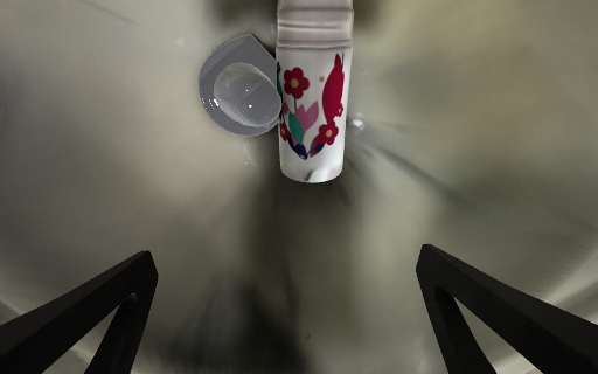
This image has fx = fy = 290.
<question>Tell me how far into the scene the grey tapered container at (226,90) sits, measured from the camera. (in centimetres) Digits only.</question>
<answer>27.0</answer>
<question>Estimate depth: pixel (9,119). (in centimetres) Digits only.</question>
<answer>21.1</answer>
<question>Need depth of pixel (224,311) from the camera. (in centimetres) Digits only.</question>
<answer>30.5</answer>
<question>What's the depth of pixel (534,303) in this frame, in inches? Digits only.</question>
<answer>2.7</answer>
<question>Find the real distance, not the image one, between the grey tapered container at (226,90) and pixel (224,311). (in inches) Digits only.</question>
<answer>8.7</answer>
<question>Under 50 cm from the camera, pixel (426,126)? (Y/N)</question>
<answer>Y</answer>
